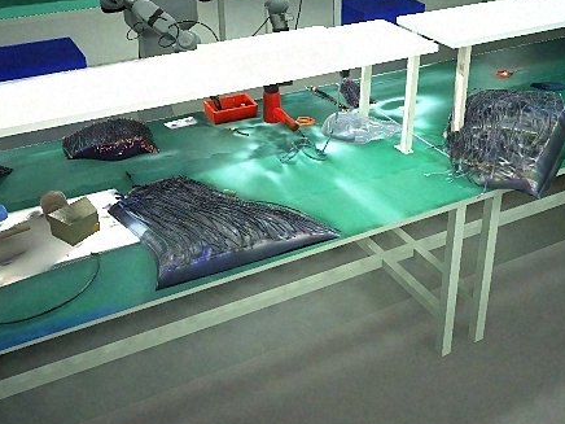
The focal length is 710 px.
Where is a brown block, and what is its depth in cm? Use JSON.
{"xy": [56, 212], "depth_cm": 205.5}
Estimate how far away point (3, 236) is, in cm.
203.2
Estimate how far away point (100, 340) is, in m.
2.76
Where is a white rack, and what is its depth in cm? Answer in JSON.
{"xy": [412, 77], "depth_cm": 243.1}
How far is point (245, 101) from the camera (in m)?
2.90
